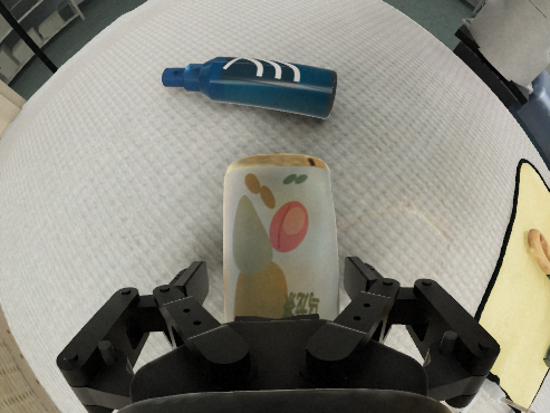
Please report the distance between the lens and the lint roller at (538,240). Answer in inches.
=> 6.0 inches
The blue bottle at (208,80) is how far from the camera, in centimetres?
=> 16.4 centimetres
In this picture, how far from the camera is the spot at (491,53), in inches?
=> 8.5 inches
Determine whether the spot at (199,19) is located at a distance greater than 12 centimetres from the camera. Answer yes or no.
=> Yes
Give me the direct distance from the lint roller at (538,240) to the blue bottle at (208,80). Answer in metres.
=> 0.375 metres
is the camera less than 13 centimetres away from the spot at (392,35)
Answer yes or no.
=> No
